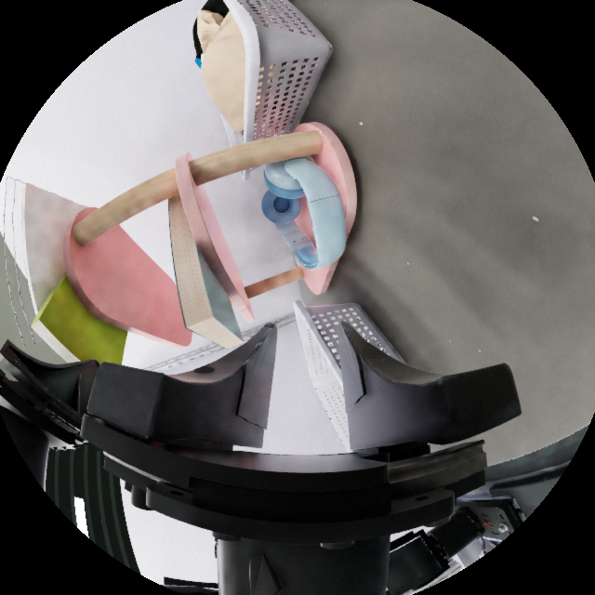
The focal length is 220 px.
Question: Compute the norm of the vector from the pink tiered shelf at (101,261) to the pale teal book at (189,261). I need it in cm.
Answer: 16.9

Question: Given point (450,411) and the pale teal book at (189,261), return the one farther from the camera.
Answer: pale teal book at (189,261)

Question: How far is the pink tiered shelf at (101,261) from me, looking through this camera in cm?
Answer: 21.2

Question: What's the length of the vector from point (75,367) to point (241,193) in cm?
Answer: 54.0

Question: Under 6 cm from the camera, the green book at (61,332)? Return a boolean.
Answer: False

